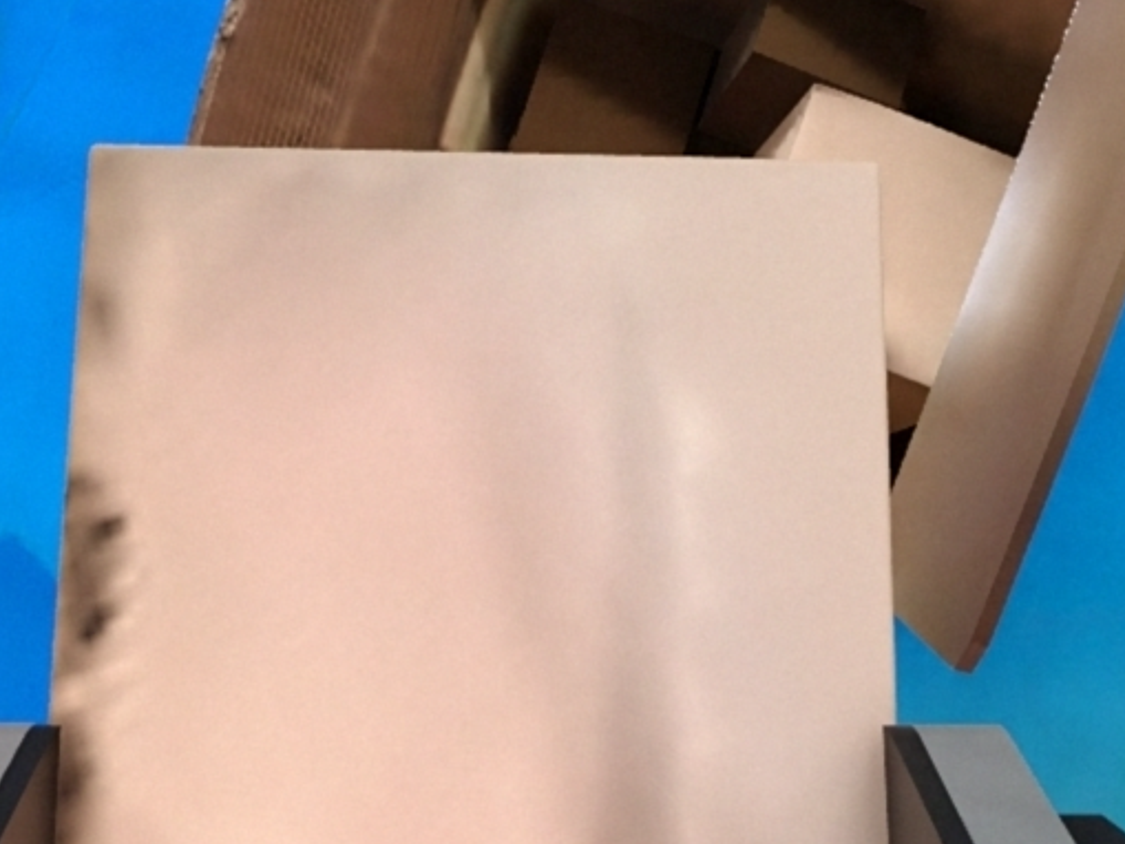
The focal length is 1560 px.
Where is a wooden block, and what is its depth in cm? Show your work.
Pixel: (317, 639)
Edges: (59, 560), (892, 577)
Apparent span = sqrt((892 - 59)**2 + (577 - 560)**2) = 833 px
True span ~ 4.8 cm
Depth = focal length * true span / apparent span = 1560 * 4.8 / 833 = 9.0 cm
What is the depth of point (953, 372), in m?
0.250
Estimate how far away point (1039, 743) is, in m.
0.366
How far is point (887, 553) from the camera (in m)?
0.091
